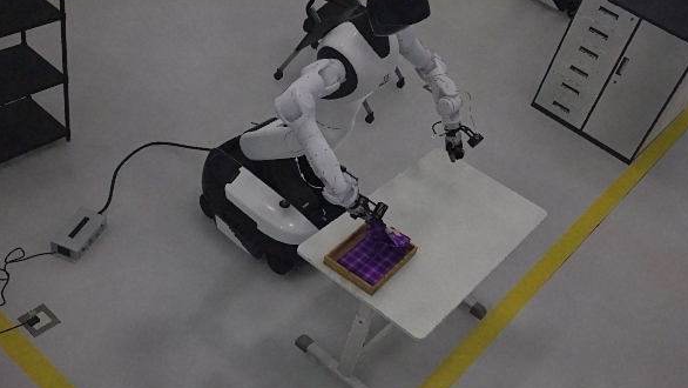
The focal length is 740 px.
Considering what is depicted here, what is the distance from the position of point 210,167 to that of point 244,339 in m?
0.82

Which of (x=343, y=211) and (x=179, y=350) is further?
(x=343, y=211)

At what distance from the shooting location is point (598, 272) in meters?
4.01

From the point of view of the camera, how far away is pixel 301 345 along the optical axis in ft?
10.53

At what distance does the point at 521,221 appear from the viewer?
315.3 cm

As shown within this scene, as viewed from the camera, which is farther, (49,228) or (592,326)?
(592,326)

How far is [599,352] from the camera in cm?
359.3

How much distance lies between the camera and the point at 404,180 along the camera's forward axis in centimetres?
323.2

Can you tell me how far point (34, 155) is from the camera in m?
3.74

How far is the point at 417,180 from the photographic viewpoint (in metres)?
3.25

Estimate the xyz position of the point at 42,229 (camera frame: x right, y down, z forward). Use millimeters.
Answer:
(-1385, 165, 3407)

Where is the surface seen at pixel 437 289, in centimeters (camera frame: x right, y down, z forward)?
(34.8, 35.7, 277.3)

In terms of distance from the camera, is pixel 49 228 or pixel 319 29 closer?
pixel 319 29

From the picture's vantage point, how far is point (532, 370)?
341.9 centimetres

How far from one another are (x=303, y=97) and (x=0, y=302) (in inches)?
64.10

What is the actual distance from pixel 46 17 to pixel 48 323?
1.36m

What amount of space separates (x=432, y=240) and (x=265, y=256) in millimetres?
898

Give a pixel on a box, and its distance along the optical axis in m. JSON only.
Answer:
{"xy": [351, 243], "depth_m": 2.875}
